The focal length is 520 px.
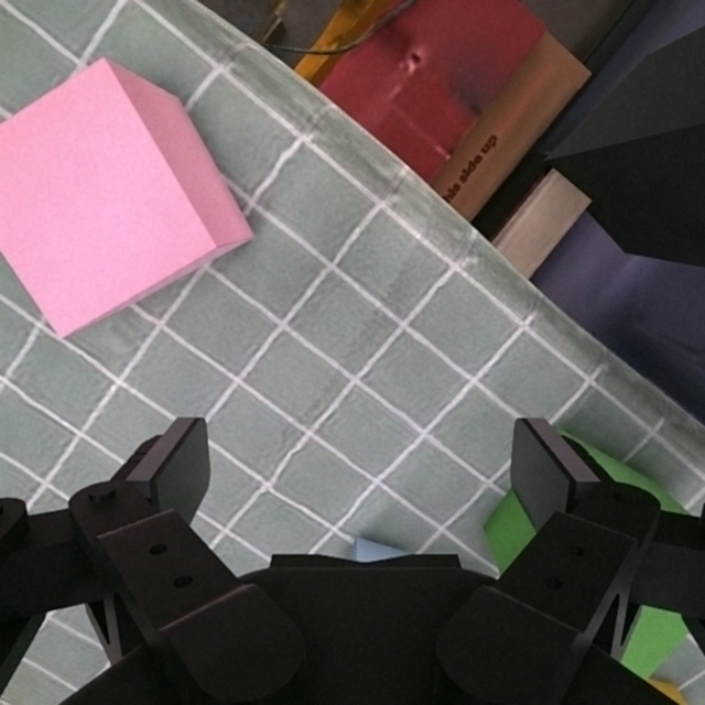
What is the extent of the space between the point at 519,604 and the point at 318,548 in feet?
0.830

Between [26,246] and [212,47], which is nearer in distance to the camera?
[26,246]

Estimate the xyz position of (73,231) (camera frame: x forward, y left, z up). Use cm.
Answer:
(18.3, 9.8, 4.2)

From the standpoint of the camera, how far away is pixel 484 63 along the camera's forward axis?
0.553 meters

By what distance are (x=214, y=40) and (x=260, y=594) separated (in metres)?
0.245

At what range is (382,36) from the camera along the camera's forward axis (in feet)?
1.795

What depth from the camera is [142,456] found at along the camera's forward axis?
127mm

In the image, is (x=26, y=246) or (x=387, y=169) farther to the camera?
(x=387, y=169)

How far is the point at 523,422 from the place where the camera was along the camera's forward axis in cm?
13.7

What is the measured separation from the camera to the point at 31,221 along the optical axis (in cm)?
18.3

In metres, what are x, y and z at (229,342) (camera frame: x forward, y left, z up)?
(0.266, 0.063, 0.005)

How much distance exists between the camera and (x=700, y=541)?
0.312 feet

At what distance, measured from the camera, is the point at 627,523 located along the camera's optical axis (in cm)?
9.2

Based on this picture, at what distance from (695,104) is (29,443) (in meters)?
0.445

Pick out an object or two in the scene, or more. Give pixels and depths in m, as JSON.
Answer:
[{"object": "pink cube", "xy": [147, 199], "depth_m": 0.180}]

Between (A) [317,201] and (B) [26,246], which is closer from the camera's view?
(B) [26,246]

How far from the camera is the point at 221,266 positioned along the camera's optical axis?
0.255m

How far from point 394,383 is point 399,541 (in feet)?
0.315
